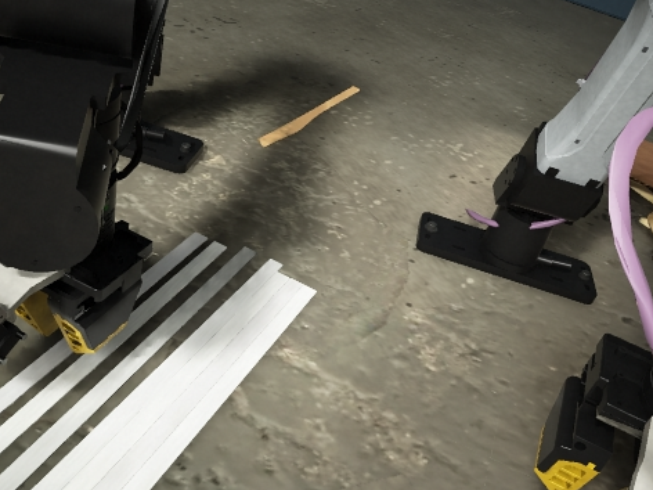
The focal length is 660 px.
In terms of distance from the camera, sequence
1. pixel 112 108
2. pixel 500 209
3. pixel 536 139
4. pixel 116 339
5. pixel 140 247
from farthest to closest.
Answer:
pixel 500 209, pixel 536 139, pixel 116 339, pixel 140 247, pixel 112 108

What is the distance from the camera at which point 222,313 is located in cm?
54.9

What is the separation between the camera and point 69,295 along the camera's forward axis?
0.397 meters

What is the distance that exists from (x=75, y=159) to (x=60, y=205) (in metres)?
0.025

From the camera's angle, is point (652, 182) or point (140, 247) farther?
point (652, 182)

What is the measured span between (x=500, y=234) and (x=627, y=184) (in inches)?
19.27

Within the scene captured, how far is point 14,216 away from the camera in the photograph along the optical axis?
11.49 inches

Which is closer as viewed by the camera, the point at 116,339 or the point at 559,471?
the point at 559,471

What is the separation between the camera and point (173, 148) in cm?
72.8

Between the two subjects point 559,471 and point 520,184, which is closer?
point 559,471

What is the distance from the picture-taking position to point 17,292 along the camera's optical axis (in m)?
0.365

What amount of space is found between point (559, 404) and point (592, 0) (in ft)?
6.392

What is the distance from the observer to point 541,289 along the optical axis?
69.9cm

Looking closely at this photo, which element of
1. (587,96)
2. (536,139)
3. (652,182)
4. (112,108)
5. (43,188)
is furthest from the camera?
(652,182)

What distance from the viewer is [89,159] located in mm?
311

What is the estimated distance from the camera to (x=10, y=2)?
0.302m

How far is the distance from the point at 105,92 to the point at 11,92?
0.136 ft

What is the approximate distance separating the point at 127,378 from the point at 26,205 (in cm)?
21.5

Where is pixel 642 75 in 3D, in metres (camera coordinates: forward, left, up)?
(0.498, -0.239, 0.128)

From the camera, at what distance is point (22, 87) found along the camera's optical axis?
0.303m

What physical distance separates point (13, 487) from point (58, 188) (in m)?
0.207

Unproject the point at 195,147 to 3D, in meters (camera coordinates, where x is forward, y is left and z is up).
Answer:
(0.742, 0.147, 0.109)

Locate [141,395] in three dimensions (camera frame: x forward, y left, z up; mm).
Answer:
(462, 130, -106)
